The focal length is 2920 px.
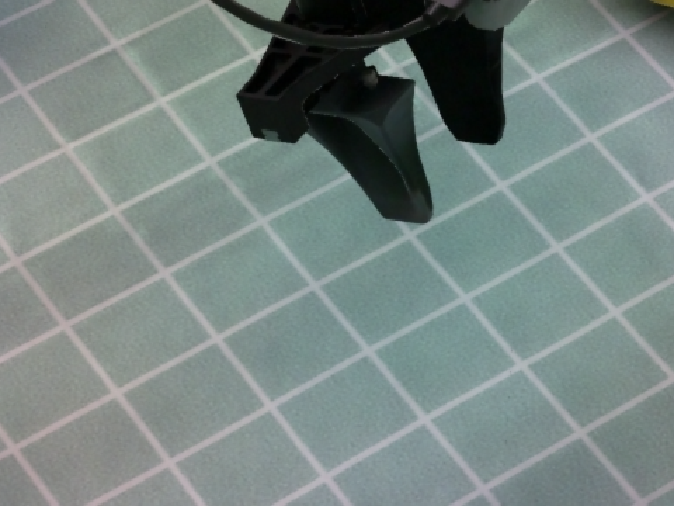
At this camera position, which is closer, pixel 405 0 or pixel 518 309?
pixel 405 0

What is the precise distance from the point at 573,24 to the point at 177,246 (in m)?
0.209

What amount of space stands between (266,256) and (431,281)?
0.227 feet

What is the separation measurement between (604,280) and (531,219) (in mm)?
42

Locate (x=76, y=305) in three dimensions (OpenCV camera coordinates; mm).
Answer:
(-106, 21, 1187)

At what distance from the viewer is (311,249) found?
47.44 inches

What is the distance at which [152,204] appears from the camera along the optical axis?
1.218 meters

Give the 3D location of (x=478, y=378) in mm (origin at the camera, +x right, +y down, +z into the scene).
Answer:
(56, 50, 1168)

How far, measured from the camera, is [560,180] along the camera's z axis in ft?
4.029

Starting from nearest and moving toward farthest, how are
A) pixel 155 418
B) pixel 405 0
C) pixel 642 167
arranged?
pixel 405 0 → pixel 155 418 → pixel 642 167

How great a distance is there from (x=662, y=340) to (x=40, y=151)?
0.899ft

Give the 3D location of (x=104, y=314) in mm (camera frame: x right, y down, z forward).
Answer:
(-94, 25, 1185)

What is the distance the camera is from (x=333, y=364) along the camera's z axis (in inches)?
46.09

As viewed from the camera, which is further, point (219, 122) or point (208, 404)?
point (219, 122)

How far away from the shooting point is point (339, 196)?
122.1 centimetres

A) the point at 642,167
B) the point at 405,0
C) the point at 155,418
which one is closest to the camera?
the point at 405,0

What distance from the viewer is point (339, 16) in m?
1.026

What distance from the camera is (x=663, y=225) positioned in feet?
3.983

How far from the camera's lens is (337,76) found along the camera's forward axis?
3.375 ft

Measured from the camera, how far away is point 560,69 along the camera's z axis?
4.146 ft

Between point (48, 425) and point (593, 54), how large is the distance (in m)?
0.297

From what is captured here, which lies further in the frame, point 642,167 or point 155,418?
point 642,167

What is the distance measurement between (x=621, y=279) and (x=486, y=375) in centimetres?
7.4
